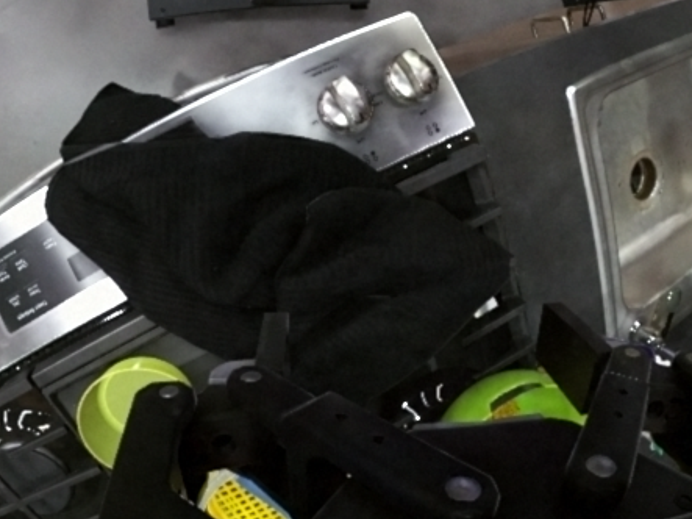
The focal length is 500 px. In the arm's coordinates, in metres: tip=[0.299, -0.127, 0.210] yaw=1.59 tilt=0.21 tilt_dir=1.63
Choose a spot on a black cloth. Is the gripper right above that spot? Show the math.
Black cloth: pixel (261, 227)
Spot straight below the gripper: (276, 189)
Offset right in the picture ≈ -0.018 m
Offset up in the picture ≈ -0.025 m
Picture right, in the arm's axes = (cos(yaw), sin(yaw)) = (cos(1.59), sin(1.59)) = (-0.019, 1.000)
Picture up, in the arm's axes = (-sin(yaw), cos(yaw)) = (-1.000, -0.019)
Move = offset right × picture right + offset up × picture up = -0.018 × (-0.019, 1.000) + (-0.025) × (-1.000, -0.019) = (0.025, -0.018) m
Goal = tip + move = (0.299, -0.127) + (0.025, -0.018) = (0.324, -0.145) m
Distance to move = √(0.025² + (-0.018)²) = 0.031 m
Lined up (within 0.02 m)? 0.031 ≥ 0.02, so no
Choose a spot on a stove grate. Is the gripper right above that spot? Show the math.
Stove grate: pixel (481, 210)
Spot straight below the gripper: (276, 189)
Offset right in the picture ≈ 0.203 m
Offset up in the picture ≈ -0.029 m
Picture right, in the arm's axes = (cos(yaw), sin(yaw)) = (cos(1.59), sin(1.59)) = (-0.019, 1.000)
Picture up, in the arm's axes = (-sin(yaw), cos(yaw)) = (-1.000, -0.019)
Move = offset right × picture right + offset up × picture up = 0.203 × (-0.019, 1.000) + (-0.029) × (-1.000, -0.019) = (0.025, 0.204) m
Goal = tip + move = (0.299, -0.127) + (0.025, 0.204) = (0.324, 0.077) m
Distance to move = √(0.025² + 0.204²) = 0.206 m
Lined up (within 0.02 m)? 0.206 ≥ 0.02, so no
